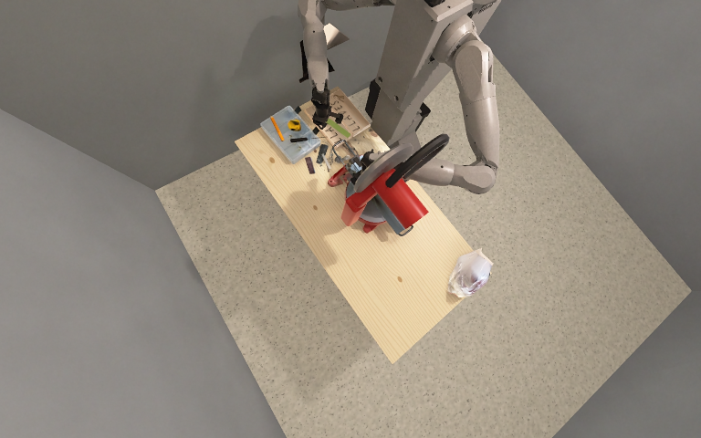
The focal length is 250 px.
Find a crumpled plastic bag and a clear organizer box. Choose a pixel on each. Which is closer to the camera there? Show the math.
Crumpled plastic bag: pixel (462, 284), depth ≈ 122.1 cm
Clear organizer box: pixel (306, 131), depth ≈ 137.9 cm
Comparison: 122.1 < 137.9
Answer: crumpled plastic bag
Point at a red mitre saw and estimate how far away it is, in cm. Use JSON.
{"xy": [393, 194], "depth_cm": 87.6}
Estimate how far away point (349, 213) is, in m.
1.061
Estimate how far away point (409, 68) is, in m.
0.989
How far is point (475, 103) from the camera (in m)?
0.904
